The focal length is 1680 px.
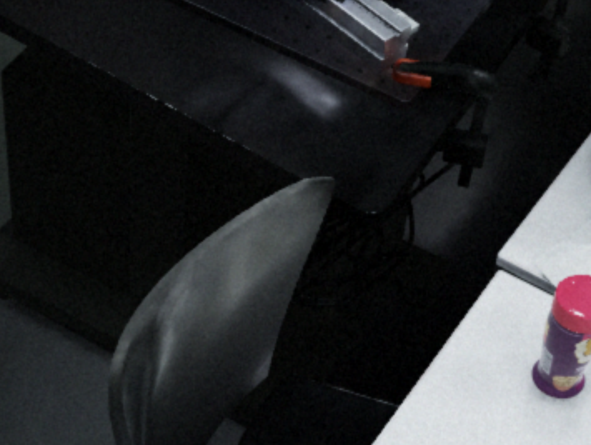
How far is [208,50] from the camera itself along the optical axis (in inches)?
68.45

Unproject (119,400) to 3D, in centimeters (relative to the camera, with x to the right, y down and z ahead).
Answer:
(-14.5, 14.7, 138.9)

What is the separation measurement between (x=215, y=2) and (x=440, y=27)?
0.24 meters

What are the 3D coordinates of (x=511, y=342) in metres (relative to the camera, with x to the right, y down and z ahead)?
(0.197, 0.109, 1.527)

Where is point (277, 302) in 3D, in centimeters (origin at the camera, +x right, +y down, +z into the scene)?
(-1.9, 8.1, 170.8)

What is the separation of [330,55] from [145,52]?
189 mm

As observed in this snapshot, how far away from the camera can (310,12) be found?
1.76 m

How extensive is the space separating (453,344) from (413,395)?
2.81 inches

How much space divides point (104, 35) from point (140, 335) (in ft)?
1.34

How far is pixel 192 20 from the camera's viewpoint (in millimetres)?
1766

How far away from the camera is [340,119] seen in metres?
1.69

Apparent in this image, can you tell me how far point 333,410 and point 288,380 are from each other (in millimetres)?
57

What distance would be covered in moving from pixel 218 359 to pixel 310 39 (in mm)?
344

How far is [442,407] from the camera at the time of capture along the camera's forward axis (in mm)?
1472

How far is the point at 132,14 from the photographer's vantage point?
176.5cm

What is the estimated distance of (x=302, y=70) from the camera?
1732 mm

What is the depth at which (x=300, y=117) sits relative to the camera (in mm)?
1687

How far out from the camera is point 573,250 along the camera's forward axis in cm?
159.9
